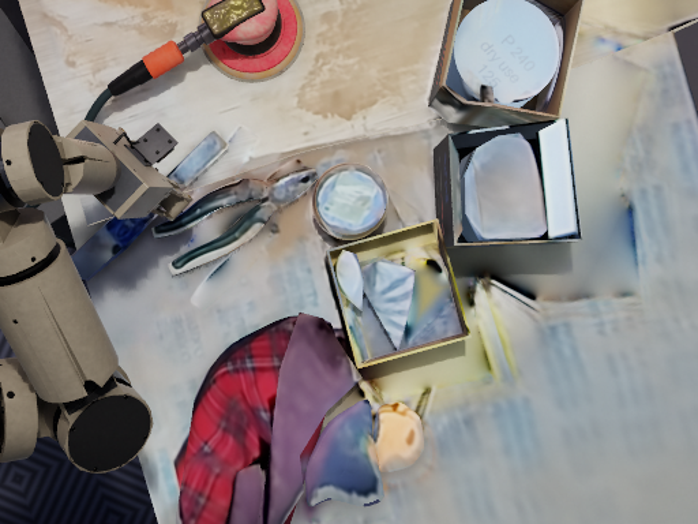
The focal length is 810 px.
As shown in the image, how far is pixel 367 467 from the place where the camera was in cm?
92.5

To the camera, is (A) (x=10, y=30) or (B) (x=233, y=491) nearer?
(B) (x=233, y=491)

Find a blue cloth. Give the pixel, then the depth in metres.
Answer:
(351, 464), 0.922 metres

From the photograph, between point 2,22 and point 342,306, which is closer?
point 342,306

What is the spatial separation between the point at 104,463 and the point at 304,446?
27.7cm

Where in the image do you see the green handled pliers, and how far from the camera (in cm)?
(274, 201), 94.6 cm

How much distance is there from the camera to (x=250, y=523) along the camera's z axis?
0.919 meters

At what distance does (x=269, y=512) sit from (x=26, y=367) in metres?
0.385

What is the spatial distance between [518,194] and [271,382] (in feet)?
1.133

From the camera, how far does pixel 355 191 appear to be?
2.924ft

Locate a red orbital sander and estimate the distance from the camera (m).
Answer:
(266, 41), 0.915 m

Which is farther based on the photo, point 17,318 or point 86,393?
point 86,393

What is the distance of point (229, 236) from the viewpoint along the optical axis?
0.942 m

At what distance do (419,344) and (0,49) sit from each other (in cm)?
93.7

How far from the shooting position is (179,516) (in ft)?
3.047

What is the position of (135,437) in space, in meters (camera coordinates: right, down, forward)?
(-0.187, 0.154, 0.715)

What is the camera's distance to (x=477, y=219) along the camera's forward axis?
0.868 metres

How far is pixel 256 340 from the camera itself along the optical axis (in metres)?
0.932

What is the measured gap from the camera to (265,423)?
926 millimetres

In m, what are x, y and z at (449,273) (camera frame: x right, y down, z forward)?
(0.112, 0.013, 0.910)

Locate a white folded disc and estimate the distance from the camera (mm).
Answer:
(348, 270), 899 mm
